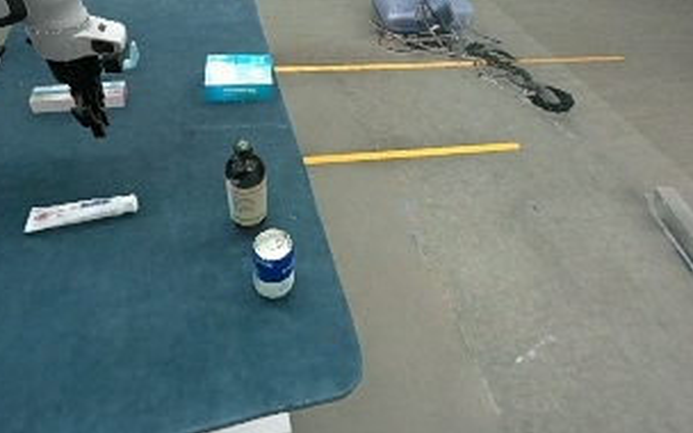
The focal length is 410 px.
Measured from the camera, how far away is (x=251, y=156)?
25.20 inches

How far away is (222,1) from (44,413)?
127.0 cm

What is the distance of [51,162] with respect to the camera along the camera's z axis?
2.652ft

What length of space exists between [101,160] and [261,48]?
56.9 cm

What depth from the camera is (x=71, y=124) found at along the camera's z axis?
884 mm

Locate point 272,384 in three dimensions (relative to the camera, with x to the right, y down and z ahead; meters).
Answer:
(-0.114, 0.236, 0.609)

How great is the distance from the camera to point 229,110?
97.4 centimetres

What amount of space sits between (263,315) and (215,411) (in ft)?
0.481

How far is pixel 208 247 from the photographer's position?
2.404 feet

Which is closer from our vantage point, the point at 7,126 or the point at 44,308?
the point at 44,308

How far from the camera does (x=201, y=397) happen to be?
58.6 centimetres

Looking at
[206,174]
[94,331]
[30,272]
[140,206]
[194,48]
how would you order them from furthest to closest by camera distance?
[194,48]
[206,174]
[140,206]
[30,272]
[94,331]

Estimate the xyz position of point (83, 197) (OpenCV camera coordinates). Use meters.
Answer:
(-0.515, -0.040, 0.766)

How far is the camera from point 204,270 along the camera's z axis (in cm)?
70.4

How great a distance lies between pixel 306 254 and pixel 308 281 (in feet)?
0.181

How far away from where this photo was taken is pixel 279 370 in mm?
621

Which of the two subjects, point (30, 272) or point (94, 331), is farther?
point (30, 272)
